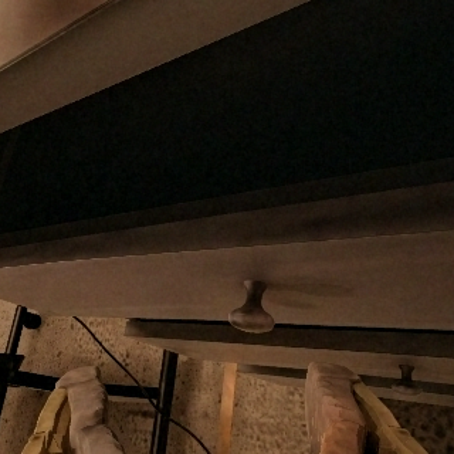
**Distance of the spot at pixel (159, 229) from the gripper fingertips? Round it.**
Roughly 0.10 meters.

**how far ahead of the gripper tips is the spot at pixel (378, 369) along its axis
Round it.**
Roughly 0.27 meters.

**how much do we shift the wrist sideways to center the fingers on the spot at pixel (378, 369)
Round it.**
0.19 meters to the right.

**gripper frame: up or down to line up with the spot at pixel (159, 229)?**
Up.

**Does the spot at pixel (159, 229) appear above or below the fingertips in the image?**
Above.

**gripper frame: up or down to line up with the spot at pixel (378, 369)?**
Down.

